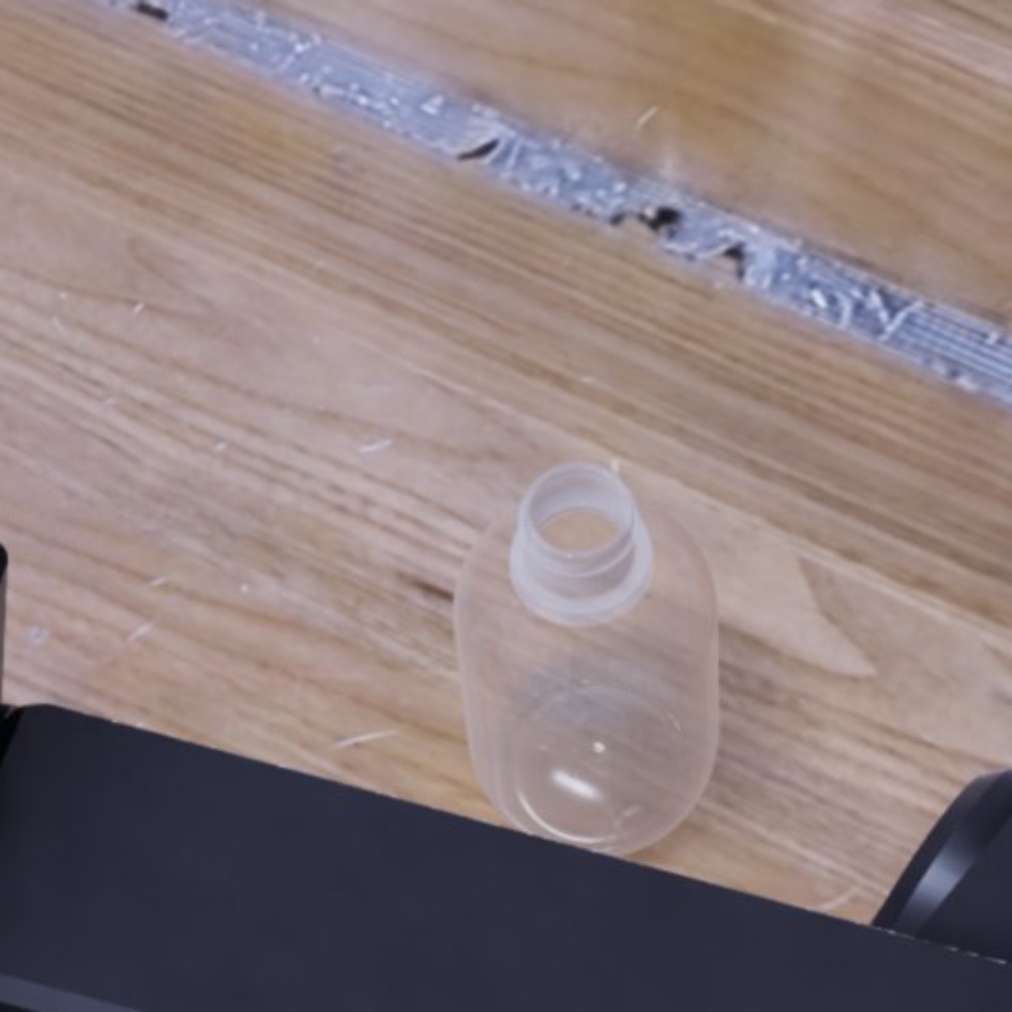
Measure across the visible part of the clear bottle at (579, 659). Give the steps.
True span ≈ 6.1 cm
Edges: (459, 667), (718, 651)
Span in the image = √((718 - 459)² + (667 - 651)²) = 259 px
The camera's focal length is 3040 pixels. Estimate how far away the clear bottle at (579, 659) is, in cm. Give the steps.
Depth = focal length × true span / span in the image = 3040 × 6.1 / 259 = 71.6 cm
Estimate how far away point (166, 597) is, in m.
0.821
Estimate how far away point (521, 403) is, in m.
0.846
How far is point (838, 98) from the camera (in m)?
0.890
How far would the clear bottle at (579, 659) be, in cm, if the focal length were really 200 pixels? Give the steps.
Depth = focal length × true span / span in the image = 200 × 6.1 / 259 = 4.7 cm
